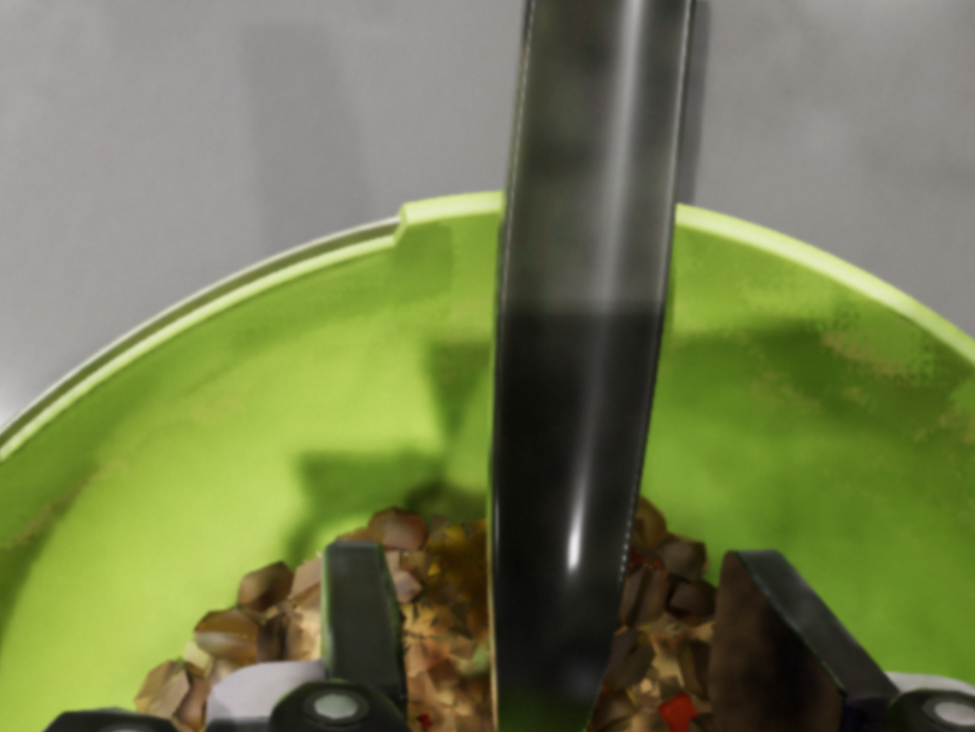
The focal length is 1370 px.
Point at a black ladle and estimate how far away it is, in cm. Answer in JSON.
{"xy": [605, 147], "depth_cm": 16.8}
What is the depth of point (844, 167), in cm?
27.3
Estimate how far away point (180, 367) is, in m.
0.20
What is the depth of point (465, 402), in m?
0.23
